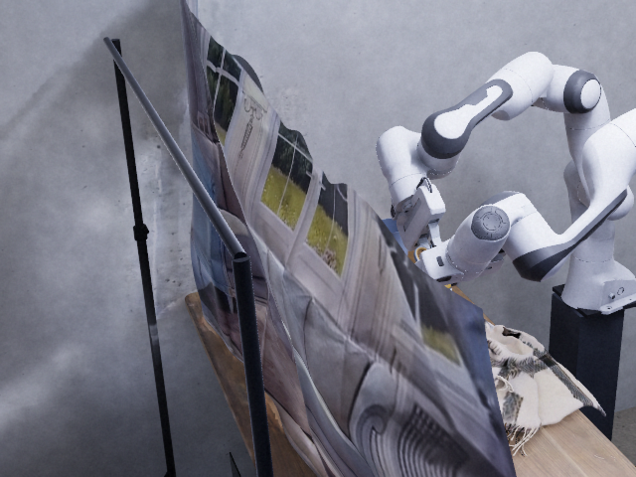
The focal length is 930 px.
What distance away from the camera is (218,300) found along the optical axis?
2348mm

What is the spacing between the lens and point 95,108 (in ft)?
8.01

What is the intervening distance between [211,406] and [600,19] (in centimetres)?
169.2

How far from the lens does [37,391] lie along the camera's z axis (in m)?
2.70

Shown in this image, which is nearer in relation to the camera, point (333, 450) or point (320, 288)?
point (320, 288)

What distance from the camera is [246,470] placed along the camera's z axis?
3.05 metres

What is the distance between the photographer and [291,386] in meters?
2.04

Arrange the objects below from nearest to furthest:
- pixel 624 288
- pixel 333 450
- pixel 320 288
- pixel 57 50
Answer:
pixel 320 288, pixel 333 450, pixel 57 50, pixel 624 288

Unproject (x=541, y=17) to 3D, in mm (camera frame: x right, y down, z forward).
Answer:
(663, -657, 2759)

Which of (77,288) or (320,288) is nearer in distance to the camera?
(320,288)

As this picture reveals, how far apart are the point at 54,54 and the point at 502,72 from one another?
111.9 cm

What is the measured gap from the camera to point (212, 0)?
2431mm

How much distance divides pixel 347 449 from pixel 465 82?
159.2cm

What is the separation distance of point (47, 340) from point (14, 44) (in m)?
0.84

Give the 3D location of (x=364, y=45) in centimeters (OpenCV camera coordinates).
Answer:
(13.0, -54.4, 261.4)

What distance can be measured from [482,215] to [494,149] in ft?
4.05

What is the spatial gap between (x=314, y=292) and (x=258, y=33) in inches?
48.58

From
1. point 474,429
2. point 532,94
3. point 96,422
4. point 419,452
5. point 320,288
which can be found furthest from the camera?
point 96,422

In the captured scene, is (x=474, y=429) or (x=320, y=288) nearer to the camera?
(x=474, y=429)

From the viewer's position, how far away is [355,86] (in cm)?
265.4

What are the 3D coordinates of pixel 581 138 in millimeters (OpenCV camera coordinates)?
(653, -247, 2299)

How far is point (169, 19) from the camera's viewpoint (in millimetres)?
2415

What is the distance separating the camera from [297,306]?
1.50 meters
